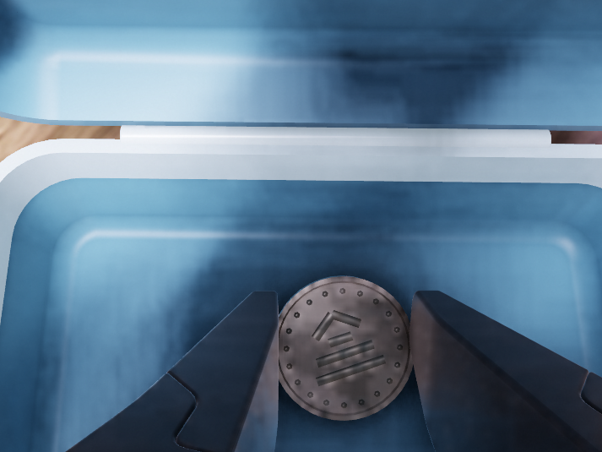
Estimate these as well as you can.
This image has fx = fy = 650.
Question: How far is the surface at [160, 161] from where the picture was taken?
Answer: That's 111 millimetres.

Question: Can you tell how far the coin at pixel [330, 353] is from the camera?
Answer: Looks like 111 millimetres.

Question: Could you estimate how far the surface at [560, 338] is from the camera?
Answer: It's about 130 millimetres away.

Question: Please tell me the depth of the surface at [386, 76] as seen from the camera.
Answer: 108 millimetres.

